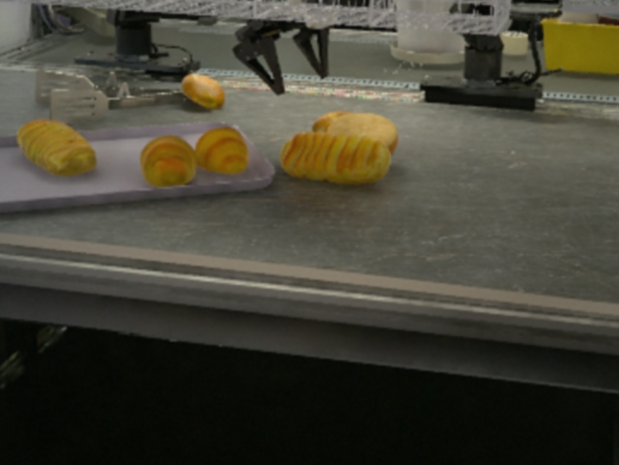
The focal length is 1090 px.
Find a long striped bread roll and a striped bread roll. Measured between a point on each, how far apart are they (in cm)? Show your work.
Long striped bread roll: pixel (54, 153), depth: about 135.4 cm
Striped bread roll: pixel (170, 158), depth: about 131.5 cm
Offset across the image: about 15.3 cm
Depth offset = 135.4 - 131.5 = 3.9 cm
Straight-line distance = sqrt(offset across the image^2 + depth offset^2) = sqrt(15.3^2 + 3.9^2) = 15.8 cm
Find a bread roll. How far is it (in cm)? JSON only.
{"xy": [223, 150], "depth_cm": 137.7}
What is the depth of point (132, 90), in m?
1.712
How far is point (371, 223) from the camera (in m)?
1.243
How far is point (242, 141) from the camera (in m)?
1.403
